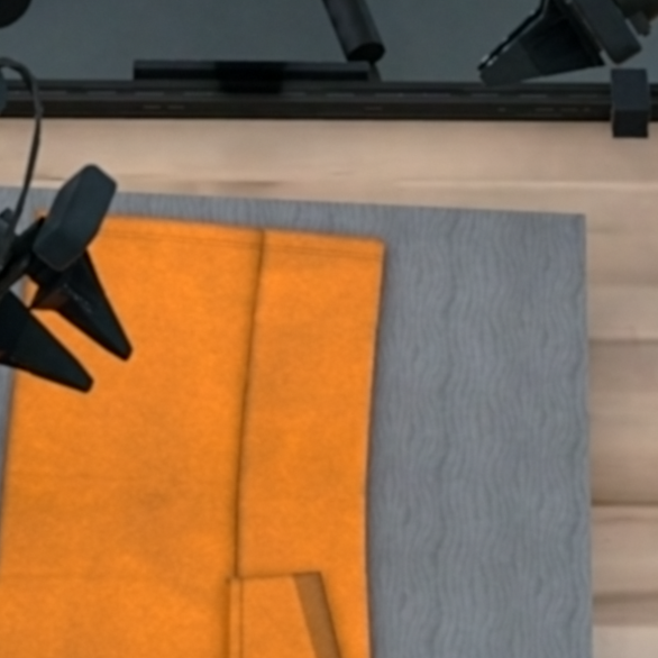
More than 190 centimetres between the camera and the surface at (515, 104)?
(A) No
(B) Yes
B
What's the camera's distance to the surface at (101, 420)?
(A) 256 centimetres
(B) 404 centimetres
A
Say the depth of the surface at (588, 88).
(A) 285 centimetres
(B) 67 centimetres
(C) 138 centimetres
A
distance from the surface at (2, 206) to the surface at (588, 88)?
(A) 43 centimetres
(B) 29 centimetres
A
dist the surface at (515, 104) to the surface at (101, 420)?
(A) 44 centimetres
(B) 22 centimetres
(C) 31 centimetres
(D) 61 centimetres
A
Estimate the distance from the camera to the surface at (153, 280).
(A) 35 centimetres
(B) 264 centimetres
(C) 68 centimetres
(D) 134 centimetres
B
